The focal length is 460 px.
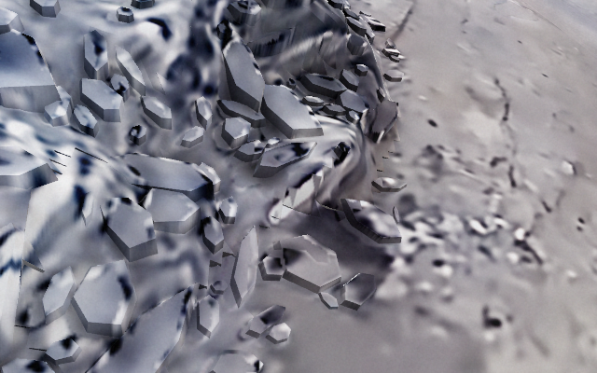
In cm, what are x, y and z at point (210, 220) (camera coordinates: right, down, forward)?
(-2.7, 1.0, 14.1)

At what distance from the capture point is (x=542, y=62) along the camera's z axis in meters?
0.306

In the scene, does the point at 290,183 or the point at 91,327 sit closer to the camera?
the point at 91,327

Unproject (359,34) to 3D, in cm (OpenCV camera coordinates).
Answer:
(2.8, -7.1, 21.4)

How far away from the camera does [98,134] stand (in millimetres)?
130

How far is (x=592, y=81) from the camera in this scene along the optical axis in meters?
0.313

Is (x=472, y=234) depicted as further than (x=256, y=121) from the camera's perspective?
Yes

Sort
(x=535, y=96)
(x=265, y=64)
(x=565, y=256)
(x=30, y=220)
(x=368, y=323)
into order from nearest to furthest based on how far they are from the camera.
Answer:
(x=30, y=220) < (x=368, y=323) < (x=265, y=64) < (x=565, y=256) < (x=535, y=96)

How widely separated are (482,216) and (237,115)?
0.114 metres

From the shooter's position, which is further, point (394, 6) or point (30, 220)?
point (394, 6)

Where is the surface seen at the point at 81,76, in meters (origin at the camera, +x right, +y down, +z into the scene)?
(-0.063, -0.032, 0.134)

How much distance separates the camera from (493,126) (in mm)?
243

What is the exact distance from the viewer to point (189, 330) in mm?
130

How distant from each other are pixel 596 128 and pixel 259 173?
0.748 feet

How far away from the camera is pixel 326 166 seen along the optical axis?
0.164 metres

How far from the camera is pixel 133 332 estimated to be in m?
0.116

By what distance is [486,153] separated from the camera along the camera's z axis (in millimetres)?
227

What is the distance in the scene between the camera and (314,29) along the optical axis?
186 millimetres

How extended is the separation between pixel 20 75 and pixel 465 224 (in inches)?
6.54

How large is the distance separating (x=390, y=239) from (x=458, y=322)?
0.122 feet

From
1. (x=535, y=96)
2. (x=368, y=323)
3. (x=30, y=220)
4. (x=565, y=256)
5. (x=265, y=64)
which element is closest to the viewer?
(x=30, y=220)

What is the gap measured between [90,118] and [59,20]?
0.101ft

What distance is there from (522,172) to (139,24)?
7.35 inches
